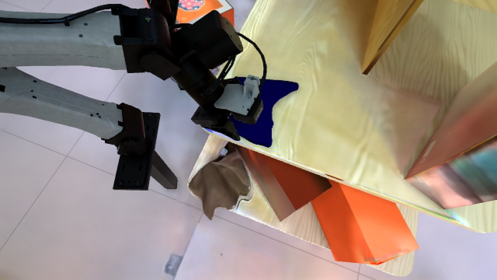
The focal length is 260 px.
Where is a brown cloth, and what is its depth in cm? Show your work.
Position in the image: (210, 187)
Endpoints: (201, 202), (243, 163)
Apparent size = √((243 − 201)² + (202 − 163)²) = 57 px
Physical size ≈ 19.4 cm
Depth = focal length × physical size / apparent size = 260 × 19.4 / 57 = 88.5 cm
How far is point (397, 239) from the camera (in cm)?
59.2
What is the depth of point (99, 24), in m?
0.320
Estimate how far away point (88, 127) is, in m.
0.475
